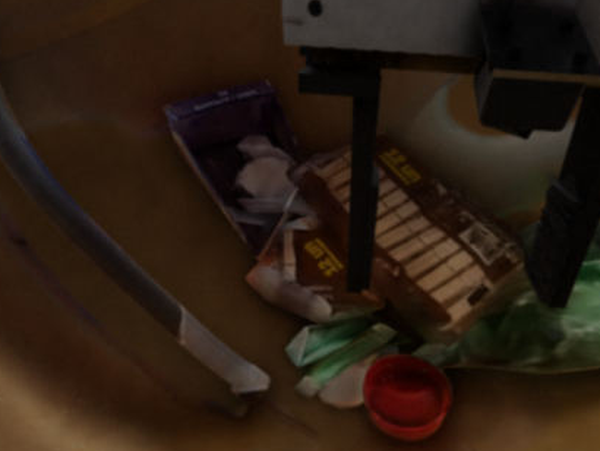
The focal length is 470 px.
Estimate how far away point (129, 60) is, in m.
0.320
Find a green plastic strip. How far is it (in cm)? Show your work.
Pixel: (335, 366)
Edge pixels: (297, 390), (388, 328)
Size in the image = √((388 − 297)² + (390 − 328)²) = 110 px
True size ≈ 7.0 cm
Distance = focal length × true size / size in the image = 470 × 7.0 / 110 = 29.9 cm
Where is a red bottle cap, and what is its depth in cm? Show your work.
Pixel: (394, 390)
Edge pixels: (364, 376), (444, 416)
Size in the image = √((444 − 364)² + (416 − 376)²) = 89 px
True size ≈ 5.1 cm
Distance = focal length × true size / size in the image = 470 × 5.1 / 89 = 26.9 cm
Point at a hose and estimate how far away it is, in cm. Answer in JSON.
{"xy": [27, 169], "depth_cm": 23.5}
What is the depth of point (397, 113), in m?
0.371
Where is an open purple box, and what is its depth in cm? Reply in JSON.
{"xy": [256, 107], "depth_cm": 33.9}
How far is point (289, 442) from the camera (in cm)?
26.6
